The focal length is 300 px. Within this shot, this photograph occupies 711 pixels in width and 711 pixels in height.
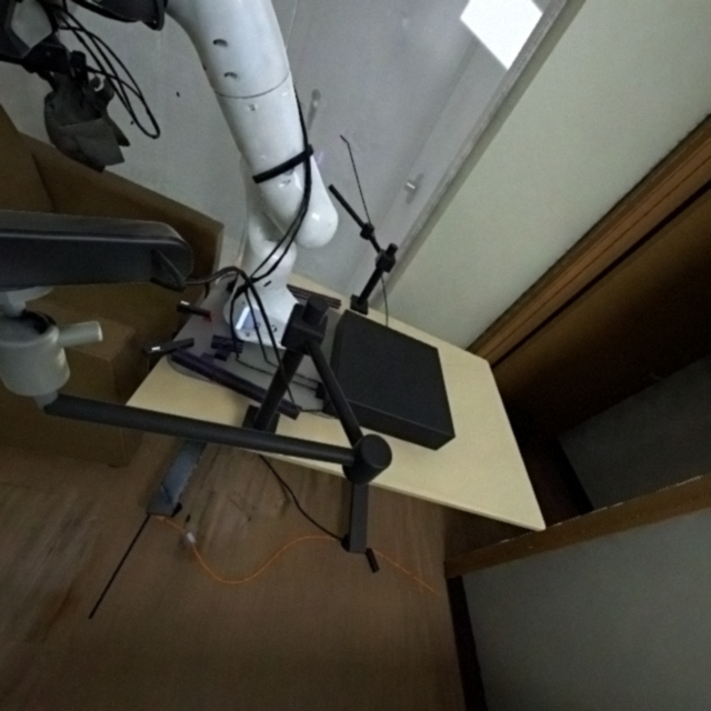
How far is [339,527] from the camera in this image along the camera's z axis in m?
1.32

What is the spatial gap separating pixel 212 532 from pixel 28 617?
1.534 ft

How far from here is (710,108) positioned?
40.72 inches

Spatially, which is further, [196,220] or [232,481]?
[232,481]

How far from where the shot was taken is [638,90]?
100.7 cm

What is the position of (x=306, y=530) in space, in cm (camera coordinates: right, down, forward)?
(-20.7, 73.3, 125.6)

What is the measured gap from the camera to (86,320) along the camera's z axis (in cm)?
68.2

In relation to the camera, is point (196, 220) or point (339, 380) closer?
point (339, 380)

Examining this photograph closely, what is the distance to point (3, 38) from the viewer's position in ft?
1.55

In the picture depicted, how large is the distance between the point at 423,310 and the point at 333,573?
4.242 feet

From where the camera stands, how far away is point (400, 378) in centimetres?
84.8

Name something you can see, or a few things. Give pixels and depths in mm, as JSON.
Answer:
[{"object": "grey towel", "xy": [88, 129], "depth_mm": 734}]

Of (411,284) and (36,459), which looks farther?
(411,284)

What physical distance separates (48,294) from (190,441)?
26.05 inches

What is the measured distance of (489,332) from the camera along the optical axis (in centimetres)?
167.2

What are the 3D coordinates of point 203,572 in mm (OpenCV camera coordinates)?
(-519, 744, 1026)

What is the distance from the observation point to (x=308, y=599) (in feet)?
3.63

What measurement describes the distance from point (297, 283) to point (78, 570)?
1113 mm
